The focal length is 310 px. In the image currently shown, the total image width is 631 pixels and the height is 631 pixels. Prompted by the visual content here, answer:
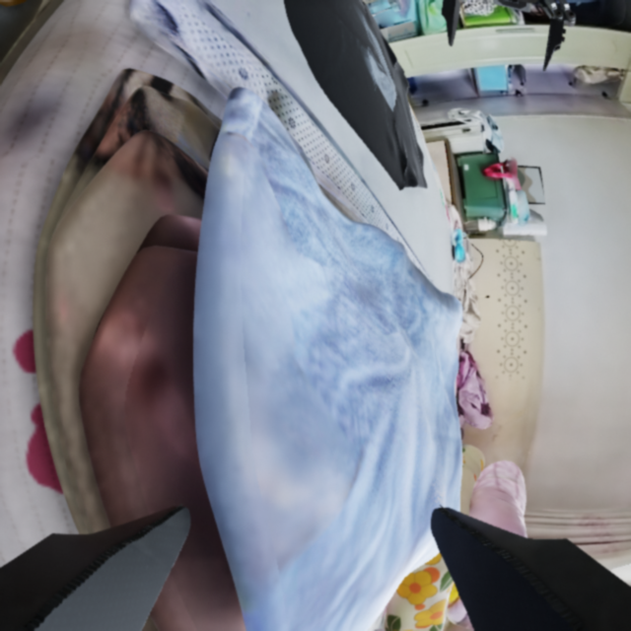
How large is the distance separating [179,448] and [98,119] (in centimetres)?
12.7

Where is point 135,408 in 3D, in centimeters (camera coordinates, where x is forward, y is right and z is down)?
(7.4, -5.0, 2.6)

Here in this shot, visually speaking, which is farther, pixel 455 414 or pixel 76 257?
pixel 455 414

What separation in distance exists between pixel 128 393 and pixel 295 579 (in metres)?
0.07

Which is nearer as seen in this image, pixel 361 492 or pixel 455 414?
pixel 361 492

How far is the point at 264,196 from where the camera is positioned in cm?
10.5

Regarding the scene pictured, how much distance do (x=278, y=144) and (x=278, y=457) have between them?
0.13m

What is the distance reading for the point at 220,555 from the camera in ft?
0.28

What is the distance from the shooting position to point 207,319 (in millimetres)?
74

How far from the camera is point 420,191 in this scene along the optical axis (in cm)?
62.9

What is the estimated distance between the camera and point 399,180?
1.481 ft

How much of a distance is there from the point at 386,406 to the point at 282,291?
0.07 metres

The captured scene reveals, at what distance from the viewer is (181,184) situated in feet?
0.37

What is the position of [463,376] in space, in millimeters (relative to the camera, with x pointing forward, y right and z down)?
(1571, 814, 333)

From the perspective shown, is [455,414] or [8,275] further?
[455,414]

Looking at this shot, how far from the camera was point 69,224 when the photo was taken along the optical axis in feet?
0.23

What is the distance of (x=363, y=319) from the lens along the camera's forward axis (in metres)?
0.16
